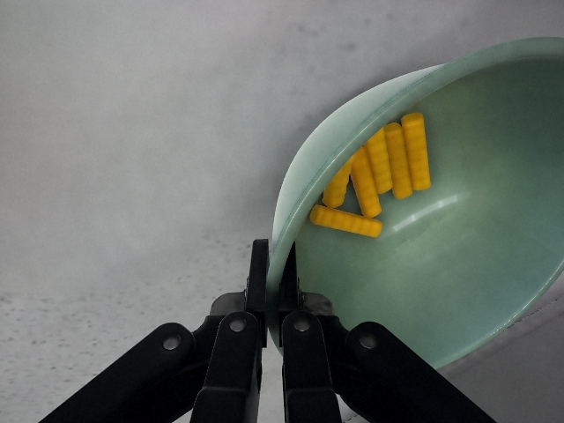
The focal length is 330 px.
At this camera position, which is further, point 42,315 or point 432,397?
point 42,315

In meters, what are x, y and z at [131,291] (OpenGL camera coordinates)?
(-0.100, -0.053, -0.218)

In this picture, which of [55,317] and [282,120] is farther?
[55,317]

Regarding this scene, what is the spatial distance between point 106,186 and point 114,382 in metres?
0.122

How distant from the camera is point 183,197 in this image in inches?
7.61

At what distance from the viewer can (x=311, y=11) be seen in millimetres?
160

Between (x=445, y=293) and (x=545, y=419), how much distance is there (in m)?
0.274

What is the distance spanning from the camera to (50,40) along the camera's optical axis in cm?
13.8

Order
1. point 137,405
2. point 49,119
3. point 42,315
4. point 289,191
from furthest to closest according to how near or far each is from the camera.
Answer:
point 42,315, point 49,119, point 289,191, point 137,405

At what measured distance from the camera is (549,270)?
0.573 feet

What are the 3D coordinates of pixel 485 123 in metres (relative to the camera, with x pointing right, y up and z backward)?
(0.107, 0.046, -0.174)

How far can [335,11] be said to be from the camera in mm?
163

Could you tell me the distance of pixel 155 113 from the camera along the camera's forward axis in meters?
0.165

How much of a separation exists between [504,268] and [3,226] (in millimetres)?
278

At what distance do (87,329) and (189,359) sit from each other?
17.6cm

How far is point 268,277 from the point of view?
0.110m

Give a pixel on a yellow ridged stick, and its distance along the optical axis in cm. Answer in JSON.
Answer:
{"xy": [378, 161], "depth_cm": 18.4}

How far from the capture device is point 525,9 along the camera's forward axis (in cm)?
19.0
